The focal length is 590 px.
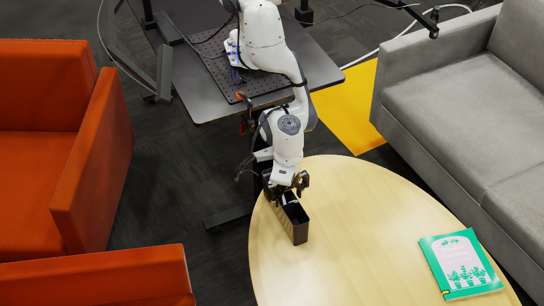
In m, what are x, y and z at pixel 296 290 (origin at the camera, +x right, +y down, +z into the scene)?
(0.074, 0.421, 1.818)

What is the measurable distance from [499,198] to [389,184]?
1.478 feet

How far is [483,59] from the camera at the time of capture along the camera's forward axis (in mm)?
2834

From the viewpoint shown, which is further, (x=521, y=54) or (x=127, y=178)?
(x=127, y=178)

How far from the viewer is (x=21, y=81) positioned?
2.323 metres

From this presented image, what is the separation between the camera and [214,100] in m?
2.133

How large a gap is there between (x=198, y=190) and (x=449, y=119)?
3.903ft

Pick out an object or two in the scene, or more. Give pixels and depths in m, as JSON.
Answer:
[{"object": "green book", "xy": [456, 258], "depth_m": 1.882}]

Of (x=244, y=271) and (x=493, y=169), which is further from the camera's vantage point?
(x=244, y=271)

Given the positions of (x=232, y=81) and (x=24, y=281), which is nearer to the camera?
(x=24, y=281)

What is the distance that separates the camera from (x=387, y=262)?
6.195ft

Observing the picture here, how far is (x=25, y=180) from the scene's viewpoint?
90.47 inches

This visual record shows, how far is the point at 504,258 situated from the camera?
2298mm

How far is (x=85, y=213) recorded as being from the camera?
211.3cm

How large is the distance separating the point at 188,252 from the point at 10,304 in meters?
0.863

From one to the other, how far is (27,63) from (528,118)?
205.7 centimetres

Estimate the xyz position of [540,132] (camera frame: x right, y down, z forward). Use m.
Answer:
(1.113, -0.085, 2.466)

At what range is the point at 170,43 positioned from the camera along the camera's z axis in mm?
2350
